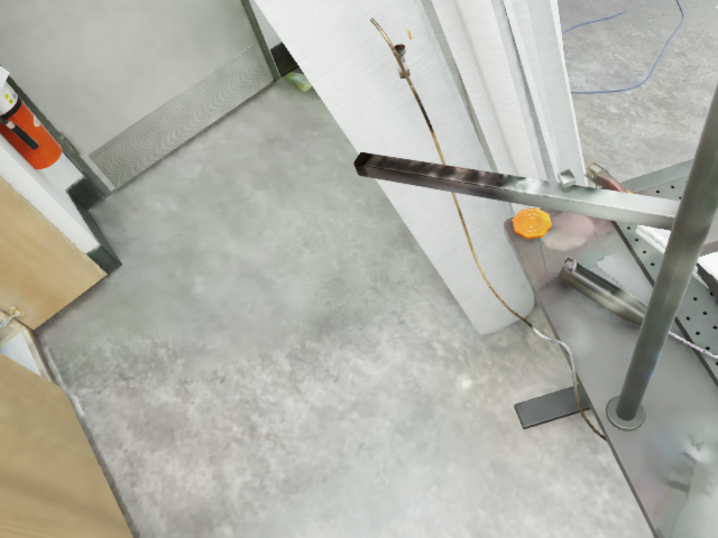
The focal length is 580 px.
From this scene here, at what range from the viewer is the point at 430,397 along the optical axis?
69.72 inches

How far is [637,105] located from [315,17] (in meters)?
1.828

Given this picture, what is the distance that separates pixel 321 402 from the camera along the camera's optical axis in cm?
183.4

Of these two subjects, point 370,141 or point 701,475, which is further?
point 370,141

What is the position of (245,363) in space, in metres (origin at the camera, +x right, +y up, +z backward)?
(-0.385, -0.320, -1.967)

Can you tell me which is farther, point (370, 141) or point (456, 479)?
point (456, 479)

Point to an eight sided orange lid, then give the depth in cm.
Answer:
[531, 223], 102.5 cm

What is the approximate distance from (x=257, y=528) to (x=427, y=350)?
729mm

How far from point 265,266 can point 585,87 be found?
4.728ft

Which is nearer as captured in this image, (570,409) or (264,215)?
(570,409)

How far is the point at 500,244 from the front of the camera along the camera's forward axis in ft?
4.730

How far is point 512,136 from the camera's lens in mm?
1021

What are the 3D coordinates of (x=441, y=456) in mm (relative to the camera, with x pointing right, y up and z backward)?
(236, -539, -1670)

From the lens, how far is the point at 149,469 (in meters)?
1.836

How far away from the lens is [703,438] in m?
0.781

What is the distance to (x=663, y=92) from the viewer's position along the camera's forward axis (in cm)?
221.9

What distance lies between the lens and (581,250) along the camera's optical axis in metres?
0.979

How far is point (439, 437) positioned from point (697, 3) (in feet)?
6.953
